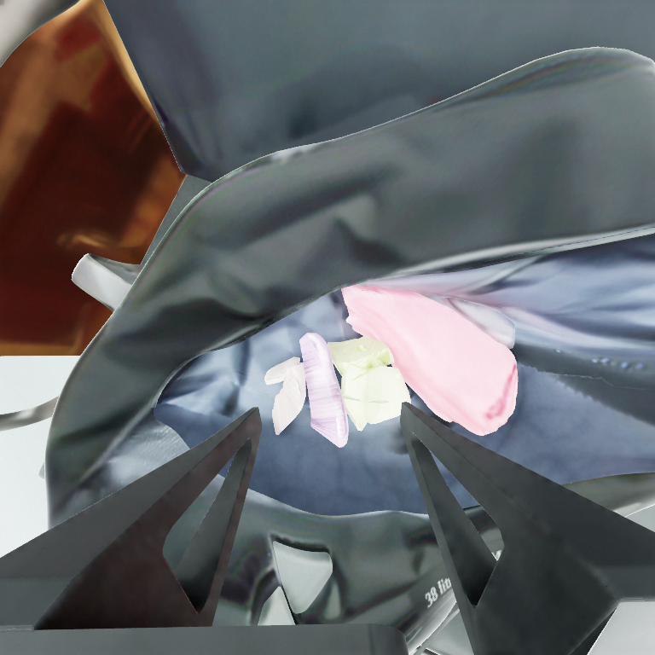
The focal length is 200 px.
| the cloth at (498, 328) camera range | 0.218 m |
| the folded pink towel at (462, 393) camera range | 0.203 m |
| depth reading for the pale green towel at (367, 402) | 0.219 m |
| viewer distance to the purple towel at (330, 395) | 0.218 m |
